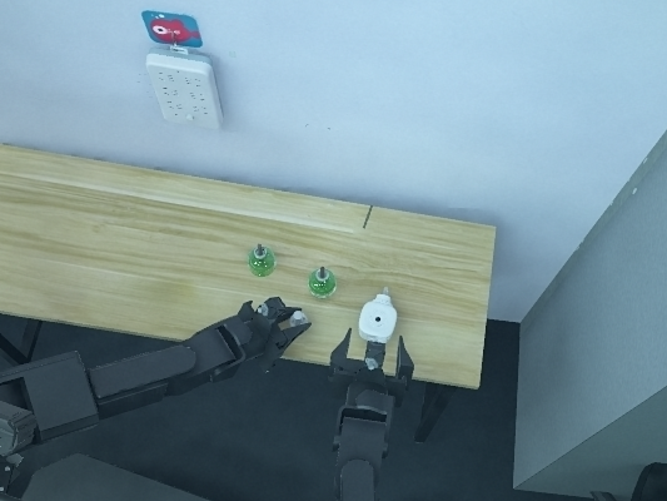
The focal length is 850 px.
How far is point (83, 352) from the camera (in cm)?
206.3
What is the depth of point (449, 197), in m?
1.56
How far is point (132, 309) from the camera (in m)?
1.42
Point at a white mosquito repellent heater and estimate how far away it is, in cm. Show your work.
Pixel: (381, 330)
Endpoints: (360, 315), (396, 315)
Size in the image = 396 - 360 = 36 px
Physical size ≈ 6.0 cm
Depth = focal length * physical size / size in the image = 850 * 6.0 / 36 = 141.7 cm
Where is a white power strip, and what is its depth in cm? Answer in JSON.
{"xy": [189, 89], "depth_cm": 122.8}
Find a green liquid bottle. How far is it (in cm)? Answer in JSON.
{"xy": [260, 266], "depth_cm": 143.1}
